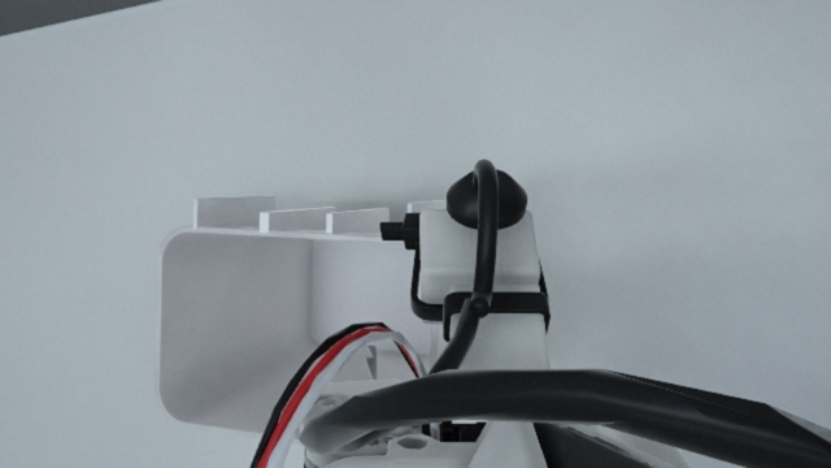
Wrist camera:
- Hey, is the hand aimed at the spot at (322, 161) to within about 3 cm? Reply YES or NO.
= NO.
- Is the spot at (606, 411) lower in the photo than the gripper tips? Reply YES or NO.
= YES.
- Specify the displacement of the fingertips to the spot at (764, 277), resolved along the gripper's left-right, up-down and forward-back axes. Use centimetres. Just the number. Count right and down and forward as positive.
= [+12.2, -0.1, +6.9]
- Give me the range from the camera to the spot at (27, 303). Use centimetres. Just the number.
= 38.5
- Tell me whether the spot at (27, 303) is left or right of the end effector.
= left
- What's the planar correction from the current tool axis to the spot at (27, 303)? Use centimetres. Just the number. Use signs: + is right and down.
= [-20.2, +4.2]
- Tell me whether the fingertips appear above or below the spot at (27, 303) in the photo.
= Below.
